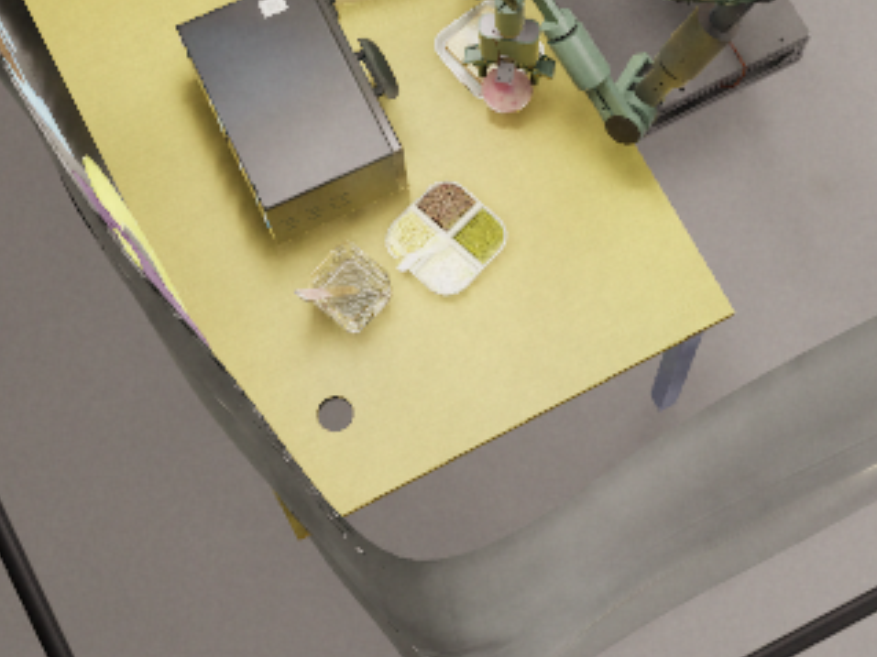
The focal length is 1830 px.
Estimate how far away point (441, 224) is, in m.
3.054
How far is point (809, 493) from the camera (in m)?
2.967
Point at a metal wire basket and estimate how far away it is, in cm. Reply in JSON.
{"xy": [378, 295], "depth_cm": 301.0}
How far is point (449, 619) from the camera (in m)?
2.101
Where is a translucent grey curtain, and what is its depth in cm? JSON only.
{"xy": [573, 589], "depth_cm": 246.3}
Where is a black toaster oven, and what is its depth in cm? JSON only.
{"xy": [273, 53], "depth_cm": 293.3}
